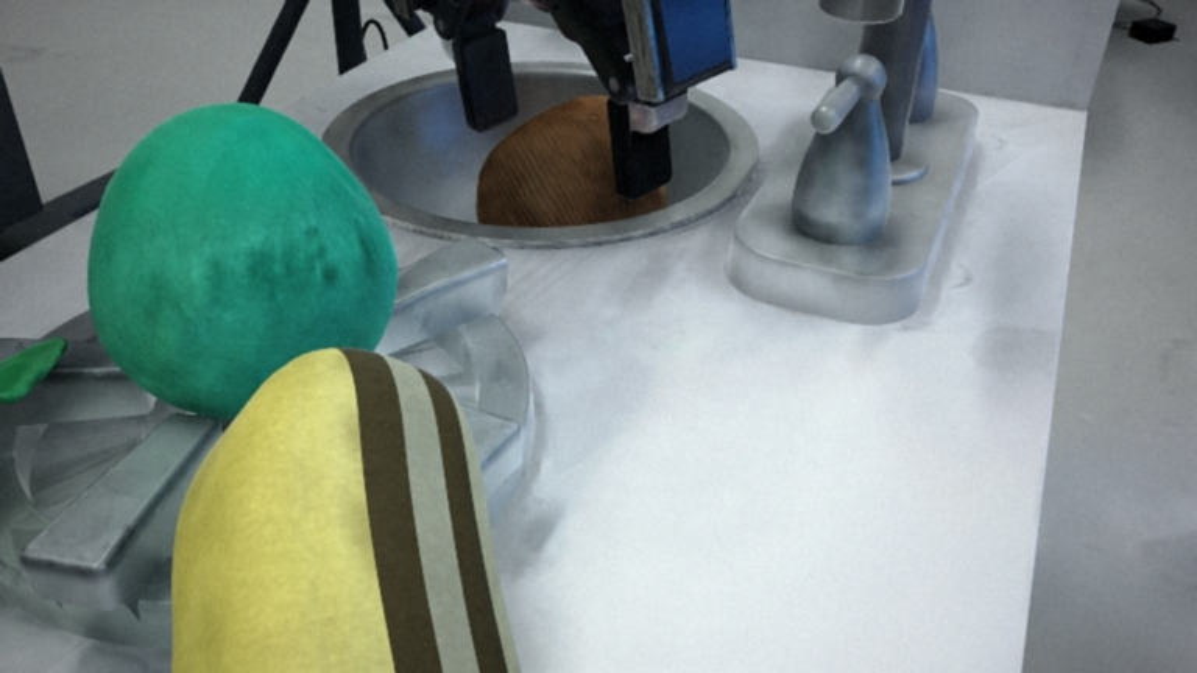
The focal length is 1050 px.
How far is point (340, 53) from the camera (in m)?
0.85
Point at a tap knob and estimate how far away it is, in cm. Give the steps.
Position in the image: (848, 175)
Edges: (834, 244), (861, 54)
Span in the image = sqrt((861 - 834)^2 + (244 - 54)^2) = 192 px
Real span: about 5.4 cm
Depth = focal length * real span / span in the image = 1050 * 5.4 / 192 = 29.5 cm
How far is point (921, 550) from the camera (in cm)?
22.8
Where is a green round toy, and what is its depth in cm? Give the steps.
Position in the image: (220, 209)
Edges: (93, 320), (366, 189)
Span in the image = sqrt((366 - 93)^2 + (320 - 189)^2) = 303 px
Real span: about 6.2 cm
Depth = focal length * real span / span in the image = 1050 * 6.2 / 303 = 21.5 cm
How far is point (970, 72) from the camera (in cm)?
44.9
